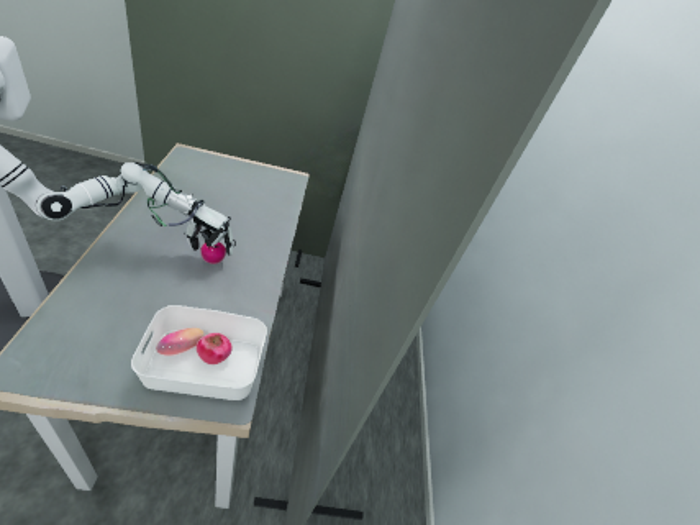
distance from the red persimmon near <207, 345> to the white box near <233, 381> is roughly 11.6 centimetres
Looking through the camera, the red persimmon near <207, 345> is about 100.3 centimetres away.
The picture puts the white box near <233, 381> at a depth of 102.0 centimetres.
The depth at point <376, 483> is 167.5 centimetres.
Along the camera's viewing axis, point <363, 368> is 69.1 centimetres out.
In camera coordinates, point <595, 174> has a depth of 109.6 centimetres.
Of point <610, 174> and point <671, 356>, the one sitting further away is point <610, 174>.
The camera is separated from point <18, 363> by 93.0 centimetres.
